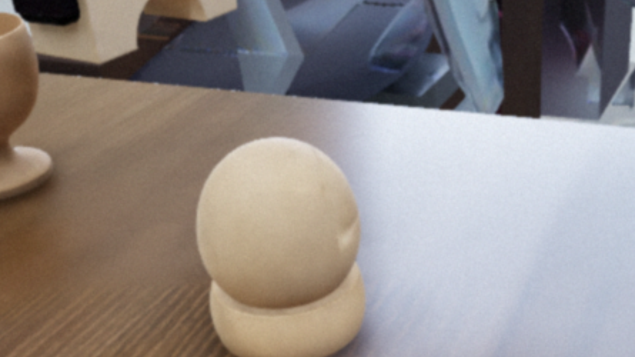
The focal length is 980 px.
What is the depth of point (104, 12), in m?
0.28
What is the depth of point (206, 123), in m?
0.41
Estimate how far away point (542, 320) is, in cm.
26.8
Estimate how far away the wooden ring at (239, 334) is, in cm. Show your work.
Physical size ≈ 4.0 cm
Edges: (215, 327), (365, 308)
Size in pixels = √((365 − 215)² + (327 − 308)²) = 151 px
Depth = focal length × physical size / size in pixels = 980 × 4.0 / 151 = 26.0 cm
